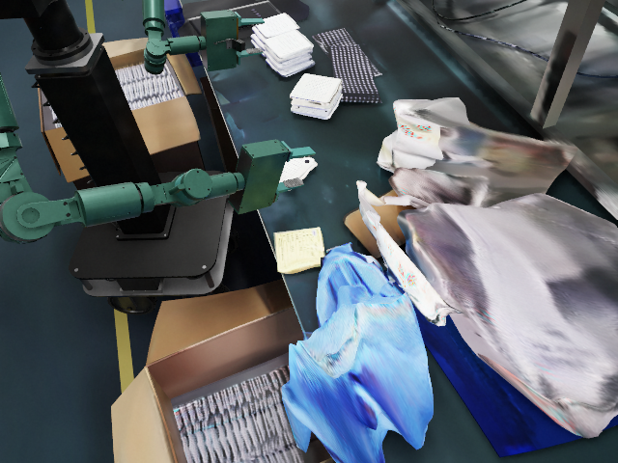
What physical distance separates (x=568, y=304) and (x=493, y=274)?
143 millimetres

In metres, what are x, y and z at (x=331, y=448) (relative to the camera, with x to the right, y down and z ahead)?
(0.038, 0.359, 0.819)

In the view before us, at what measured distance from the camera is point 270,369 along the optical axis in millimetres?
1370

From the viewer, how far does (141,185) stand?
0.83 m

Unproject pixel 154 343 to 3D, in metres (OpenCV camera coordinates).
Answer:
(-0.399, 0.291, 1.280)

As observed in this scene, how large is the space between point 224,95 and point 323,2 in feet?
2.06

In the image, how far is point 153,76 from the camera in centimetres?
192.5

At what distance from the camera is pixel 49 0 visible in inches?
39.16

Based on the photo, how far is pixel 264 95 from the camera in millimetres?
1469

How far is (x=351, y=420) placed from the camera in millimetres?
775

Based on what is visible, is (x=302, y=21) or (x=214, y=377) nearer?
(x=214, y=377)

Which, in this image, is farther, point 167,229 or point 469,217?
point 167,229

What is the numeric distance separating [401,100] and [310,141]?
0.32 m

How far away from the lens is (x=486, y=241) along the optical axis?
102.9 cm

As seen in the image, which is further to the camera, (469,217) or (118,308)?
(118,308)

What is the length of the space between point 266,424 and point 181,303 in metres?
0.40

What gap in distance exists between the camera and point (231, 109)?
4.717ft
